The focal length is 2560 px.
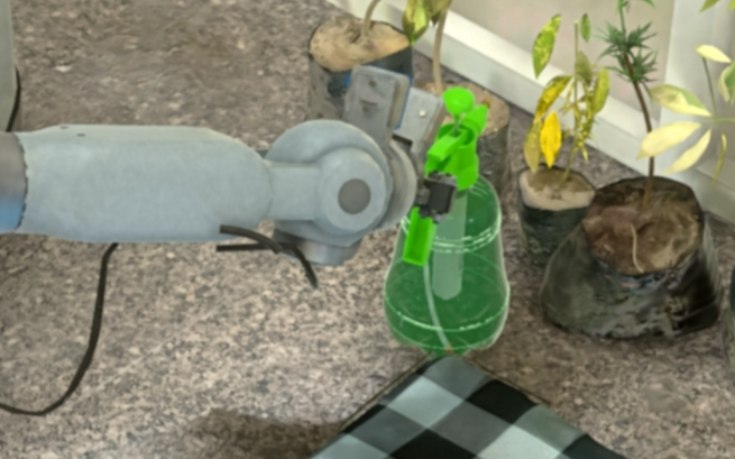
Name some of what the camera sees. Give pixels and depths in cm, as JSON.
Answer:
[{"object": "small plant bag", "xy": [539, 205], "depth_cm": 238.5}]

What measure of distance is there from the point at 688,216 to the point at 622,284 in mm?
108

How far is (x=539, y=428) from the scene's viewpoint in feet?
7.24

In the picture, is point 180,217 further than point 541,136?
No

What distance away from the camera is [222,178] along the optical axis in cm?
181.4

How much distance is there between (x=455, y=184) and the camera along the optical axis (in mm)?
2109

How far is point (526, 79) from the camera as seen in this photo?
8.512 feet

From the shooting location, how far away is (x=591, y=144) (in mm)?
2573

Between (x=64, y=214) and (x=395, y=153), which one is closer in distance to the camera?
(x=64, y=214)

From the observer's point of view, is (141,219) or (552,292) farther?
(552,292)

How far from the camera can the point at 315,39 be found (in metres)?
2.51

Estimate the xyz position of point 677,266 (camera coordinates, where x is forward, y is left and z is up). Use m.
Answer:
(2.285, -0.276, -0.033)

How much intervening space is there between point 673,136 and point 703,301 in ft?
0.68

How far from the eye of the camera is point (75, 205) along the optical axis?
1.77 m

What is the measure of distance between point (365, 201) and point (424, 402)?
40.2cm

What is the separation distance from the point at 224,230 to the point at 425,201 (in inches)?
11.23

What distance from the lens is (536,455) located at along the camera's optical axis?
7.163 feet

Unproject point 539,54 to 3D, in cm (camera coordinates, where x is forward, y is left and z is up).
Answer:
(230.5, -15.5, 15.8)
